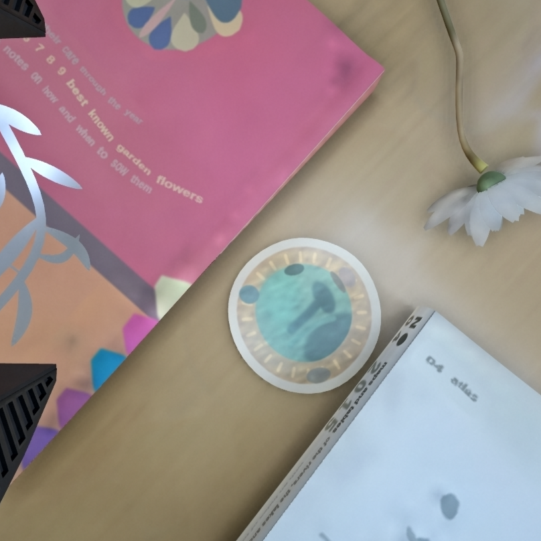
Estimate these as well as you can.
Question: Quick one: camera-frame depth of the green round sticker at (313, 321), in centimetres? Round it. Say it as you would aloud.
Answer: thirty-one centimetres

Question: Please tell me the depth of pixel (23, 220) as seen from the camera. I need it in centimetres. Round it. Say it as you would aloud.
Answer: twenty-nine centimetres

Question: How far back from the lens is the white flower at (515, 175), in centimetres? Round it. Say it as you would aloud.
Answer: thirty centimetres

